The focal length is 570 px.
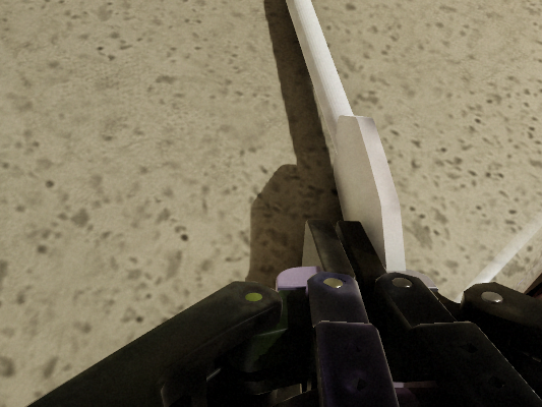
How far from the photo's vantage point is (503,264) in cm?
19.2

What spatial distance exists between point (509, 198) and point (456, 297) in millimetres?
49

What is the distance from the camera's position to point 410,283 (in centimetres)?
12.8

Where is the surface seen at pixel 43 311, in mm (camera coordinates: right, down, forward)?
(-66, 31, 162)

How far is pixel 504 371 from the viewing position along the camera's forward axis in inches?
3.71

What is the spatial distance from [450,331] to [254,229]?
3.61 inches

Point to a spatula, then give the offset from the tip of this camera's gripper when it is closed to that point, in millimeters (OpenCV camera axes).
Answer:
(380,206), offset (11, -13, -25)

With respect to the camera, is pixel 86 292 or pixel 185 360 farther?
pixel 86 292

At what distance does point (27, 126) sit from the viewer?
197 millimetres

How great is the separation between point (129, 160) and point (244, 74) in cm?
6.0

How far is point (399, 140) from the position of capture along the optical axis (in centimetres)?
21.5

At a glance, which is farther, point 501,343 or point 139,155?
point 139,155

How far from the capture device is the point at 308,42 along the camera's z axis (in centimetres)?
21.9

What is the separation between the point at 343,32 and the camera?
0.24 metres

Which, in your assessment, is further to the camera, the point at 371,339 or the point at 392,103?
the point at 392,103

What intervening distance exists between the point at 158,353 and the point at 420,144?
0.481 ft

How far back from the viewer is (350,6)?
0.838 ft

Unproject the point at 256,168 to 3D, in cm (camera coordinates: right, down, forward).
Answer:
(-0.5, -1.2, 20.0)
